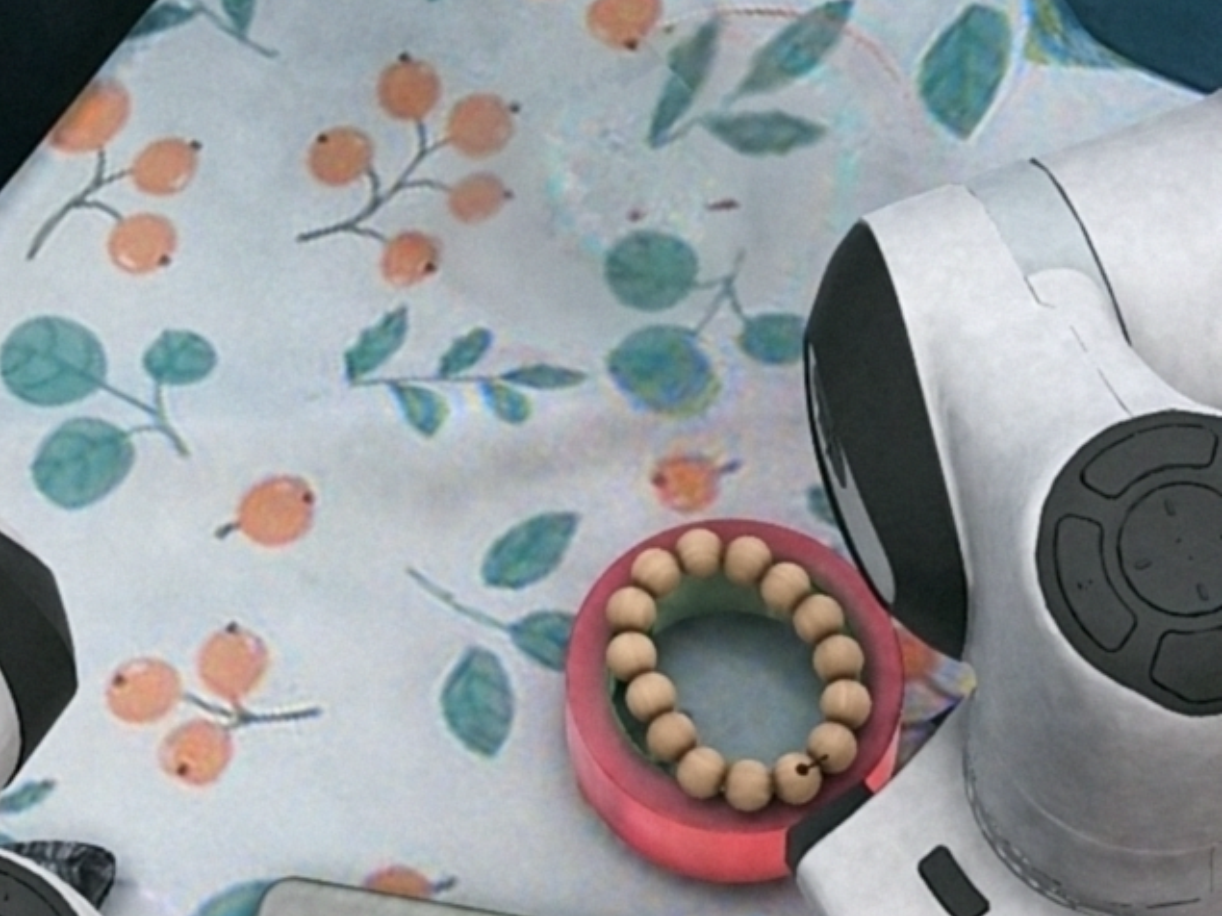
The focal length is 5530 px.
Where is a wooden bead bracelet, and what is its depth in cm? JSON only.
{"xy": [695, 772], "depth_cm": 162.4}
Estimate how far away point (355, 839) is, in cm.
167.8
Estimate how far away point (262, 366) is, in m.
1.739
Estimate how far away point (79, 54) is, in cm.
188.5
